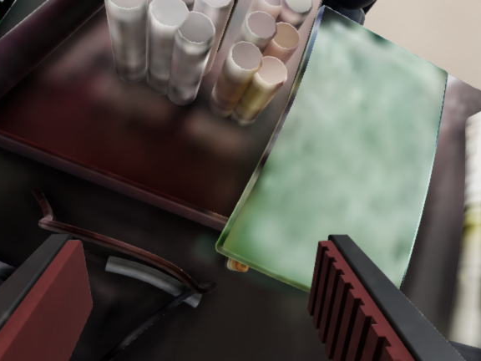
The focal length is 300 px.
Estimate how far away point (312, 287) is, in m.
0.08
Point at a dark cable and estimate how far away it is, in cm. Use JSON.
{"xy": [51, 221], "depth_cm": 11.7}
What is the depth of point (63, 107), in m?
0.15
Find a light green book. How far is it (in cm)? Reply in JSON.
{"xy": [372, 185], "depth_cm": 15.9}
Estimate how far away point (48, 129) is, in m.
0.14
